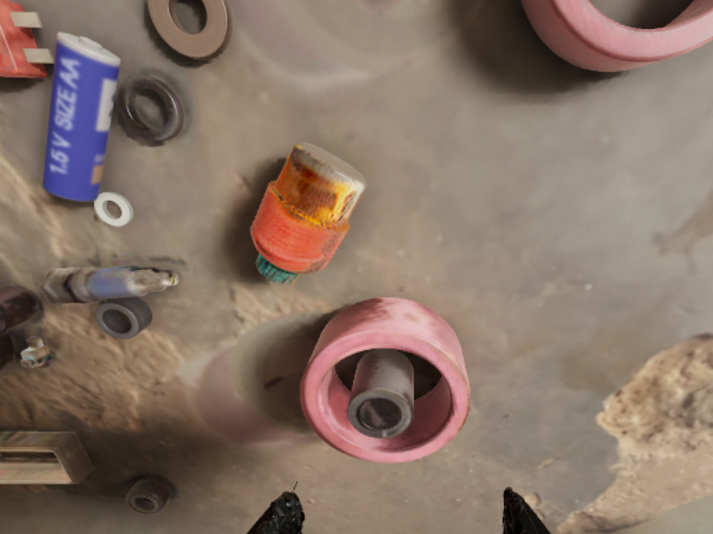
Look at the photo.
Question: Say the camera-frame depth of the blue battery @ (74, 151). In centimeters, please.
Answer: 11.8 cm

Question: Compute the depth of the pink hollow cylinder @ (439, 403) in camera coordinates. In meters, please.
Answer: 0.161 m

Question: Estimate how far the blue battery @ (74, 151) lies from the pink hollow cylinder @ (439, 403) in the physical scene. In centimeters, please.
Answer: 16.6 cm

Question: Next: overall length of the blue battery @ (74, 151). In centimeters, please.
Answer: 5.3 cm

